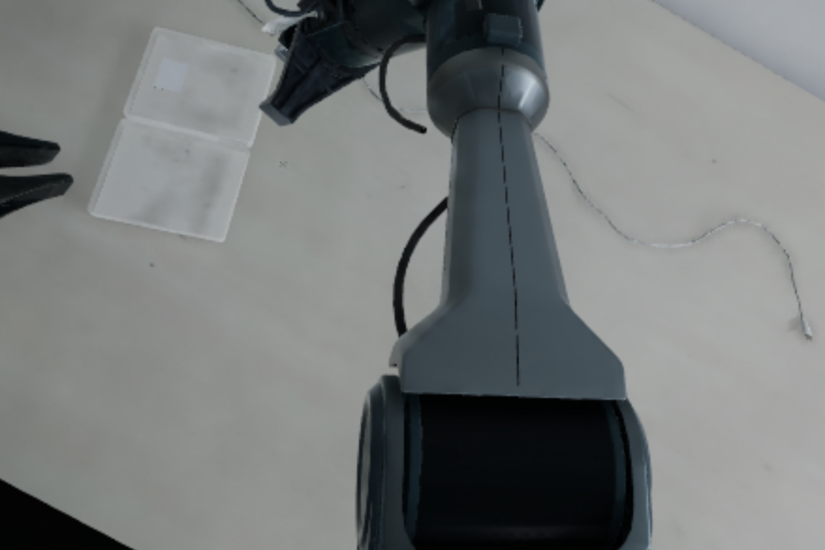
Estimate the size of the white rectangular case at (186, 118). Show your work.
Physical span: about 18.2 cm
Edge pixels: (154, 228), (210, 39)
Apparent span = sqrt((210 - 154)^2 + (228 - 39)^2) = 197 px
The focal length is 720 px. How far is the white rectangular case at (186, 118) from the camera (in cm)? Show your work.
Distance from the camera = focal length * physical span / apparent span = 720 * 18.2 / 197 = 66.5 cm
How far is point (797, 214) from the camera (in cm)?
75.4
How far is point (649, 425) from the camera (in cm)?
64.6
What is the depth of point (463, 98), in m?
0.31
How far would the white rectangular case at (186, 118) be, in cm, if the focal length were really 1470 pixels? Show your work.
Distance from the camera = focal length * physical span / apparent span = 1470 * 18.2 / 197 = 135.8 cm
